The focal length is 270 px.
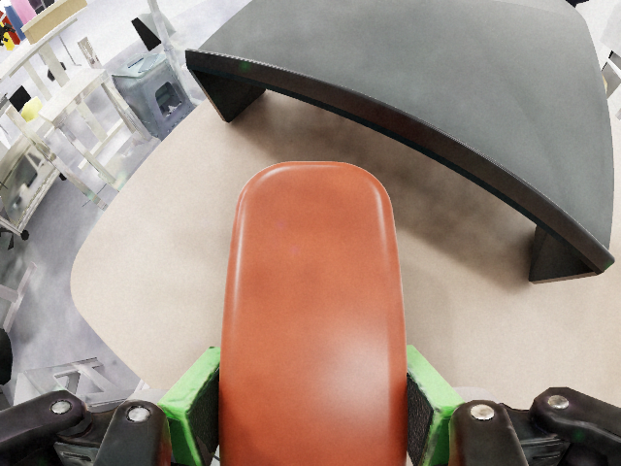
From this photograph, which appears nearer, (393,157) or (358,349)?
(358,349)

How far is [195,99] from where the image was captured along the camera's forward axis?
4.810 ft

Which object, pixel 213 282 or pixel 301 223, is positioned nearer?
pixel 301 223

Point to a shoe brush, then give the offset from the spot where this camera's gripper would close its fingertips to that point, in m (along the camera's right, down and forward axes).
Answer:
(290,217), offset (-0.006, -0.053, -0.007)

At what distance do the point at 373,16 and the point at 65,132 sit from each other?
1010mm

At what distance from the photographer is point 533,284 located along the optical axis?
4.75 inches

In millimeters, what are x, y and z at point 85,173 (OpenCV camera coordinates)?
(-1451, -386, 1295)

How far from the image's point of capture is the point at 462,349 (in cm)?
10.9

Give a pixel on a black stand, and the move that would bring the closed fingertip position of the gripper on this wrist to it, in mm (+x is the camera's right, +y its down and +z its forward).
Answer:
[438, 95], offset (47, -100, 1)

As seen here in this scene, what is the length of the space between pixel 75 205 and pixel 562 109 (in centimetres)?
190.8

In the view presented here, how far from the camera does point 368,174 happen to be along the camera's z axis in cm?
8.4

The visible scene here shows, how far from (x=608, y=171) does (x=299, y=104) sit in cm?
19.2

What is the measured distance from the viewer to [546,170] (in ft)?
0.240

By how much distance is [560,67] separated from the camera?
3.20 inches

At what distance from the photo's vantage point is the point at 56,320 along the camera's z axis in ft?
2.994

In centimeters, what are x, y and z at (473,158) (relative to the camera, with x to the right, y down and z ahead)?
(5.2, -2.4, 7.3)

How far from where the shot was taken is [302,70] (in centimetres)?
9.4

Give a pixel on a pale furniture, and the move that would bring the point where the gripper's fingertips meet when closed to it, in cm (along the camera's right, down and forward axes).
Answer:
(123, 162), offset (-73.8, -32.6, 78.3)

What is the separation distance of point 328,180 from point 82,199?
1.785m

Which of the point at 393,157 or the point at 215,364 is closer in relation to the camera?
the point at 215,364
